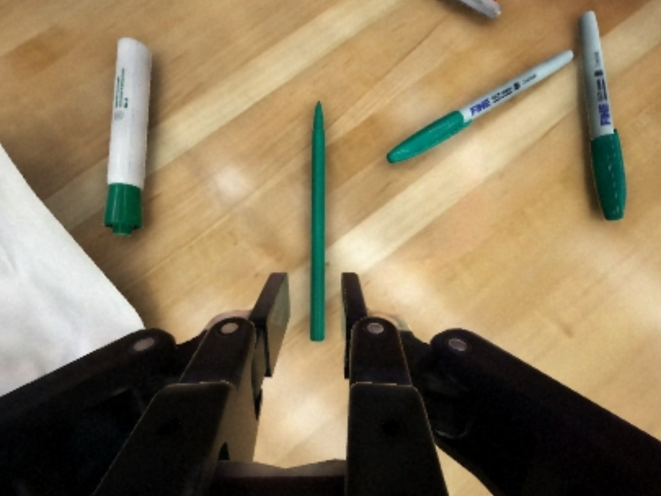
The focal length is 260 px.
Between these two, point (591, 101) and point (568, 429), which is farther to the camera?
point (591, 101)

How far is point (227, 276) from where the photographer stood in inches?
6.18

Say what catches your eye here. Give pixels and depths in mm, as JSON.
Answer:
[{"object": "green writing utensil", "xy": [319, 292], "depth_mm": 148}, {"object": "white marker", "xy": [129, 66], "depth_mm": 154}]

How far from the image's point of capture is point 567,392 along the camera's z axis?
4.8cm

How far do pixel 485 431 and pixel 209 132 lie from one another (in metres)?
0.196

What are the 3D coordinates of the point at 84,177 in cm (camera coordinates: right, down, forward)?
(-15.7, -4.5, 16.3)

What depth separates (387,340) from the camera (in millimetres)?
63

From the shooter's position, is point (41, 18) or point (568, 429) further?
point (41, 18)

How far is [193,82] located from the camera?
0.171 meters

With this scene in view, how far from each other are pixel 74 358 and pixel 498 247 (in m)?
0.255

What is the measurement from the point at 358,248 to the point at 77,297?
0.515 ft

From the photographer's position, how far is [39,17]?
17.6 centimetres

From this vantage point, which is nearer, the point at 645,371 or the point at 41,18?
the point at 645,371

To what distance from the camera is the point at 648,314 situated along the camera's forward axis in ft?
0.513

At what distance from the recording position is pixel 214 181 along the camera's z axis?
0.536ft

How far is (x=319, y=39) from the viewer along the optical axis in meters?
0.175

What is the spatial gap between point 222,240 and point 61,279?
8.3 cm

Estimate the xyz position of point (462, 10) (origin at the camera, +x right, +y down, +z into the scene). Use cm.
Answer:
(9.1, -16.4, 17.8)
